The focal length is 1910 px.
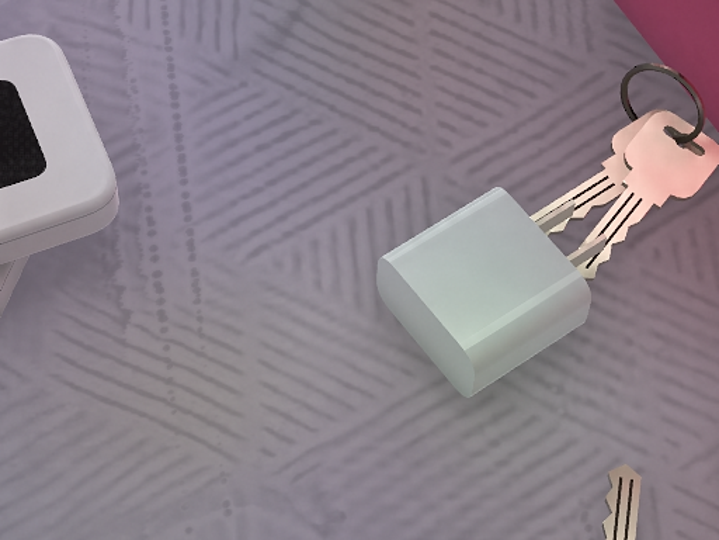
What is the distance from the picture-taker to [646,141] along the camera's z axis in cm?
50.9

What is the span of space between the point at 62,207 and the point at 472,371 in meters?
0.108

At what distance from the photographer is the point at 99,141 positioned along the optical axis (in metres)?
0.479

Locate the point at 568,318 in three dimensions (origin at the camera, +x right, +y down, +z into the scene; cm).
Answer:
(5.1, 1.2, 47.1)

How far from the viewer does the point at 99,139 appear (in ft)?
1.571

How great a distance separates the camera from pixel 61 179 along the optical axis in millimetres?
472

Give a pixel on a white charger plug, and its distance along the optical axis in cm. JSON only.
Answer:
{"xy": [457, 277], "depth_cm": 46.8}

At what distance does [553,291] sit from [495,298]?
1.5 centimetres

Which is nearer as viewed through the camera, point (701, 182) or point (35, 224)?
point (35, 224)

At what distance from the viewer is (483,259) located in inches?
18.53

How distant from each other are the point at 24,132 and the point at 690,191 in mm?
173

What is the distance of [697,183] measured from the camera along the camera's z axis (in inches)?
19.88

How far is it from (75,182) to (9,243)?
2.2 centimetres

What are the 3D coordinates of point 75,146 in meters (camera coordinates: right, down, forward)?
(-0.071, -0.031, 0.477)

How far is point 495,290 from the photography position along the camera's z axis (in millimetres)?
466

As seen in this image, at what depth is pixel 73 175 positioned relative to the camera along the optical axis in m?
0.472
